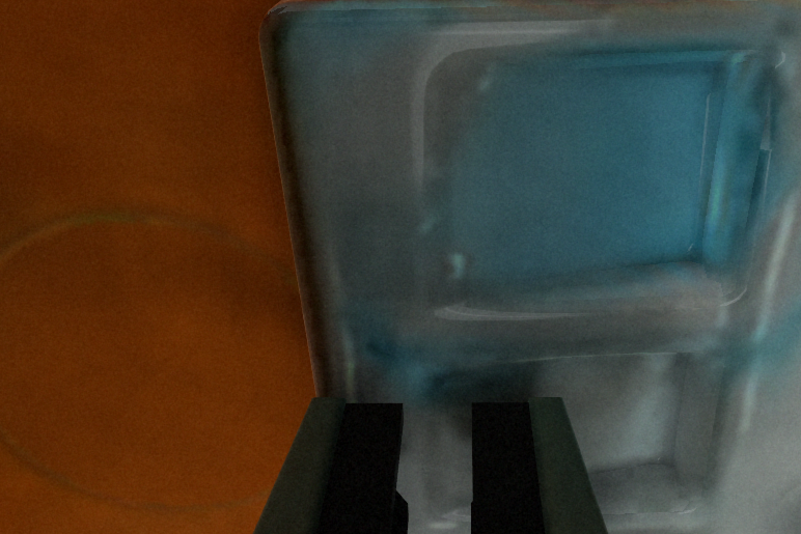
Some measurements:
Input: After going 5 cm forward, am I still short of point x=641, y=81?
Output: No
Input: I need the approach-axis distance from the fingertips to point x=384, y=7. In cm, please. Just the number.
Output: 1.4
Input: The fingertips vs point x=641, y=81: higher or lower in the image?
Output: Lower
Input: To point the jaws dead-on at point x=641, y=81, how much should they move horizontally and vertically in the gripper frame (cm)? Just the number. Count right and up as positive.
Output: 2.6, 4.8
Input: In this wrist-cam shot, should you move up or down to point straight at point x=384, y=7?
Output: up
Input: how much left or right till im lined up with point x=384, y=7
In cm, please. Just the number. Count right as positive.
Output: -0.6
